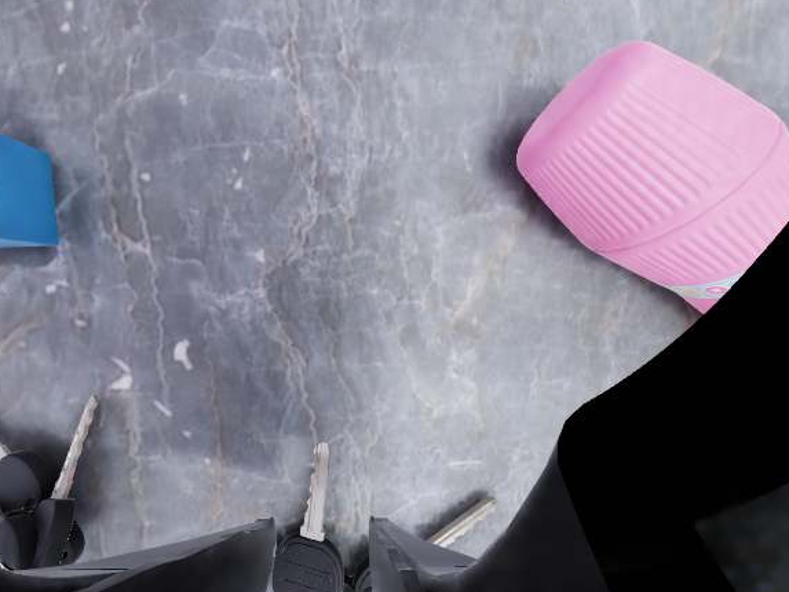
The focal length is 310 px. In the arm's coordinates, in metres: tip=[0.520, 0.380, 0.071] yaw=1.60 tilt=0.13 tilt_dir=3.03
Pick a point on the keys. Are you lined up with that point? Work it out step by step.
Keys: at (14, 474)
Going straight down, the gripper lands at: (326, 464)
Error right in the picture ≈ -0.104 m
Error up in the picture ≈ 0.003 m
Picture right, in the arm's axes = (cos(yaw), sin(yaw)) = (cos(1.60), sin(1.60)) = (-0.029, 1.000)
Picture up, in the arm's axes = (-sin(yaw), cos(yaw)) = (-1.000, -0.029)
Move = error right · picture right + error up · picture up = -0.104 · (-0.029, 1.000) + 0.003 · (-1.000, -0.029) = (0.000, -0.104) m
Goal = tip + move = (0.520, 0.380) + (0.000, -0.104) = (0.520, 0.276) m
Length of the move = √(0.000² + (-0.104)²) = 0.104 m
Lined up (within 0.02 m)? 0.104 ≥ 0.02, so no
